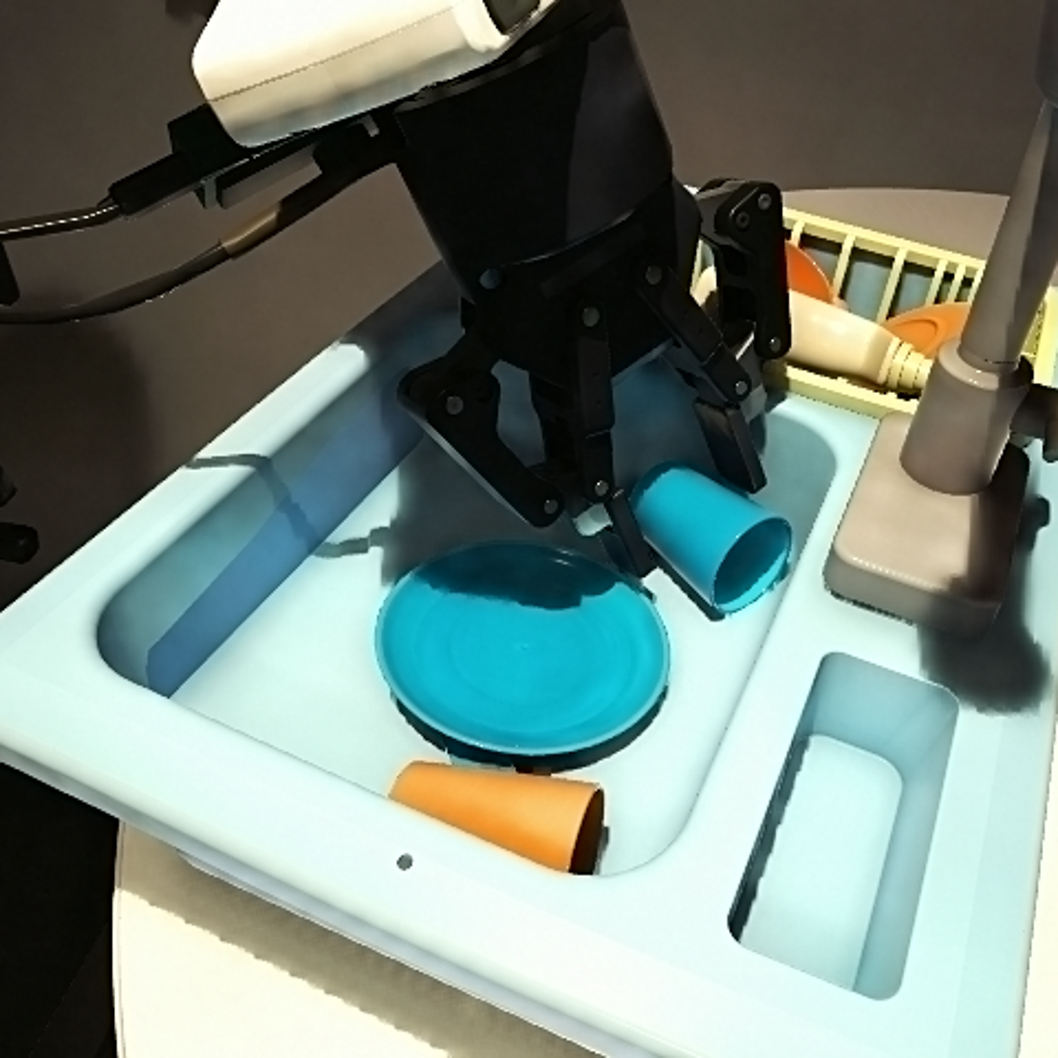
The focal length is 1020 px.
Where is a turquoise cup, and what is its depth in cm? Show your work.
Position in the image: (710, 530)
Endpoints: (682, 577), (728, 489)
Size in pixels = sqrt((728 - 682)^2 + (577 - 489)^2) = 99 px
True size ≈ 3.6 cm
Depth = focal length * true size / size in pixels = 1020 * 3.6 / 99 = 37.1 cm
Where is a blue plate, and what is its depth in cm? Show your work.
Position in the image: (598, 646)
Endpoints: (375, 648), (670, 648)
Size in pixels = 670 - 375 = 295 px
True size ≈ 9.9 cm
Depth = focal length * true size / size in pixels = 1020 * 9.9 / 295 = 34.2 cm
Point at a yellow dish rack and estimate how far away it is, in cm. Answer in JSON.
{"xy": [962, 265], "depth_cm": 46.1}
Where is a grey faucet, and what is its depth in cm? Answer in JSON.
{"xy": [922, 483], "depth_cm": 32.0}
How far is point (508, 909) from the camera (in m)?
0.22
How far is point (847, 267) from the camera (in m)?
0.49
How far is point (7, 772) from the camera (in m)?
1.51
